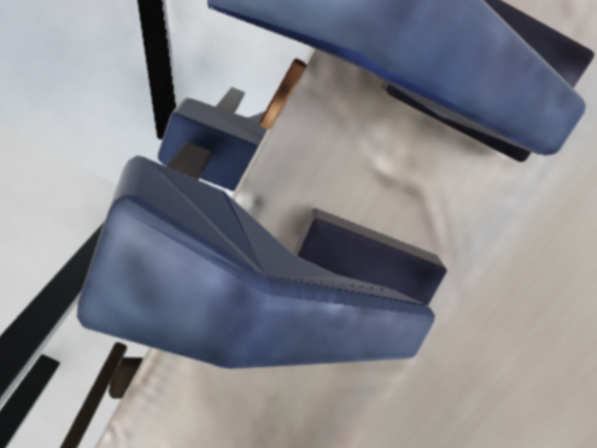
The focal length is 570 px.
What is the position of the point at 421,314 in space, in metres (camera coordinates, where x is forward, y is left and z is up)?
(0.120, -0.026, -0.019)

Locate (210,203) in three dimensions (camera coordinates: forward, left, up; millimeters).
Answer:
(106, 16, 4)

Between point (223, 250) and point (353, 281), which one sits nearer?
point (223, 250)

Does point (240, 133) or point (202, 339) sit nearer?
point (202, 339)

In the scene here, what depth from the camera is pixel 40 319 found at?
567 mm

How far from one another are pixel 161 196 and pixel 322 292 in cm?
3.3

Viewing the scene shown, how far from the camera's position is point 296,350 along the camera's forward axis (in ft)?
0.33

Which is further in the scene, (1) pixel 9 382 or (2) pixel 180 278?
(1) pixel 9 382

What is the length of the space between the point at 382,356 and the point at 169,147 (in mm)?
103

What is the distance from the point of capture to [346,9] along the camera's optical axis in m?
0.08

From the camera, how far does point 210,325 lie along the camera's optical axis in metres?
0.09

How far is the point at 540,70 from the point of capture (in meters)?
0.10

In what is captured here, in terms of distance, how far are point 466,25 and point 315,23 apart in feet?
0.07

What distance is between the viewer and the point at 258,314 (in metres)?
0.09

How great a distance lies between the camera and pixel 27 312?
56.5cm

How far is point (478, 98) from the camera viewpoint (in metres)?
0.09

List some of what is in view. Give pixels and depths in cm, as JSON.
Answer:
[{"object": "blue clamp", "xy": [485, 73], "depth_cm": 9.0}]
